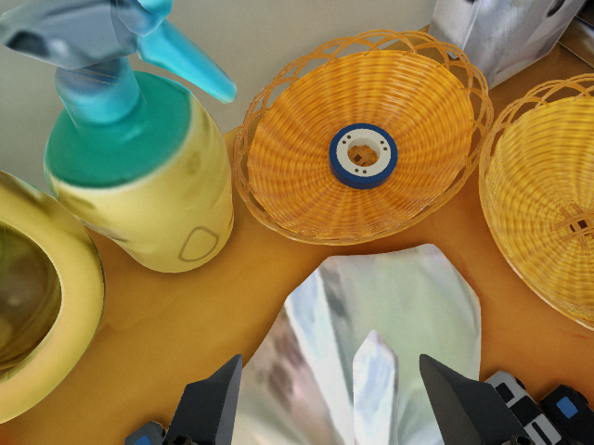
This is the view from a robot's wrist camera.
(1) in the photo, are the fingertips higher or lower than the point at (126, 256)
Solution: The fingertips are lower in the photo.
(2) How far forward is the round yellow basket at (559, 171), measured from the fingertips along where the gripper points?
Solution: The remaining forward travel before the fingers are even with the round yellow basket at (559, 171) is 20.9 centimetres.
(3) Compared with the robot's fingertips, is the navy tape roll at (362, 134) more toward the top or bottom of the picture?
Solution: The navy tape roll at (362, 134) is closer to the top edge than the robot's fingertips.
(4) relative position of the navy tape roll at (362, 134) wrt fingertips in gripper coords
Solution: To touch the navy tape roll at (362, 134), the robot must shift its gripper 3.8 centimetres right, 7.8 centimetres up and 20.9 centimetres forward.
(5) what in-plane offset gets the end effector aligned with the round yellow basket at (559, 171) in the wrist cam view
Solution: Centering the claw on the round yellow basket at (559, 171) means moving it 19.2 centimetres right and 5.1 centimetres up.
